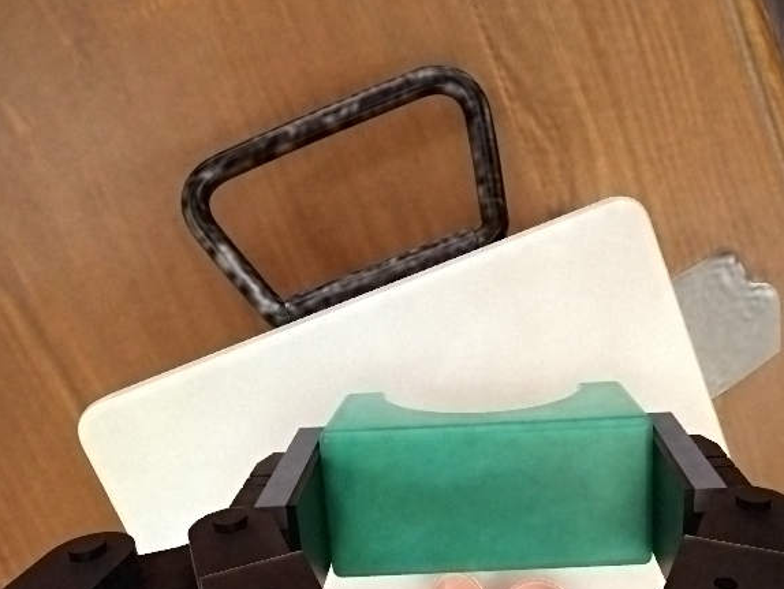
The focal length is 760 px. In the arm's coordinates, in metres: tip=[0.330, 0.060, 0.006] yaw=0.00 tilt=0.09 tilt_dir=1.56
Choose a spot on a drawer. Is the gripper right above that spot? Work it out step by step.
Drawer: pixel (424, 86)
Where the gripper would land: (484, 422)
Error right in the image ≈ -0.014 m
Error up in the image ≈ 0.088 m
Image right, in the arm's axes = (cos(yaw), sin(yaw)) = (cos(0.00), sin(0.00)) = (1.000, 0.000)
Image up, in the arm's axes = (-sin(yaw), cos(yaw)) = (0.000, 1.000)
Move = error right × image right + error up × image up = -0.014 × (1.000, 0.000) + 0.088 × (0.000, 1.000) = (-0.014, 0.088) m
Target = tip + move = (0.330, 0.060) + (-0.014, 0.088) = (0.316, 0.148) m
Length of the move = √((-0.014)² + 0.088²) = 0.089 m
Lined up (within 0.02 m)? 0.089 ≥ 0.02, so no
